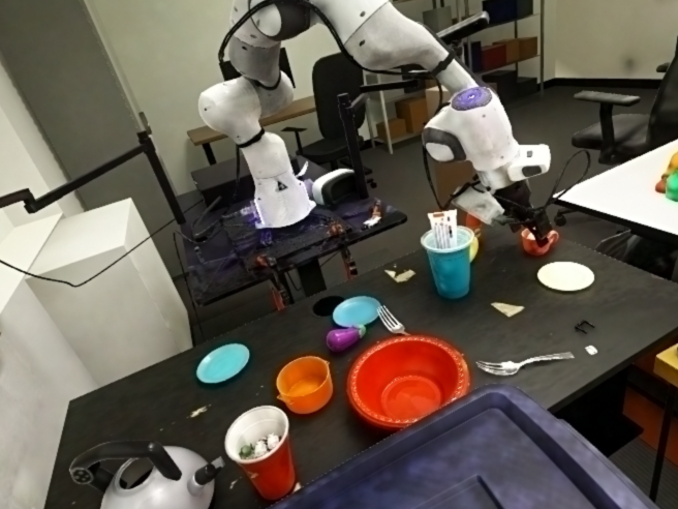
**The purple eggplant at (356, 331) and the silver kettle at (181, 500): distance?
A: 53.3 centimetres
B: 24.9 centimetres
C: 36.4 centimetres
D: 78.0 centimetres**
C: 36.4 centimetres

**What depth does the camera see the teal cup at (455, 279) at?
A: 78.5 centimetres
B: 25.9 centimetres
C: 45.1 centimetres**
A: 78.5 centimetres

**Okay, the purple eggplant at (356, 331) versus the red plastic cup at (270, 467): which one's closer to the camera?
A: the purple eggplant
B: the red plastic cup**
B: the red plastic cup

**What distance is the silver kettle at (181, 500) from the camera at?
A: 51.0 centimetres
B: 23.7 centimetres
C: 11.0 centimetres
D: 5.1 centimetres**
A: 51.0 centimetres

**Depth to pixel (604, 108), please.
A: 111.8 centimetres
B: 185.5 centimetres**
B: 185.5 centimetres

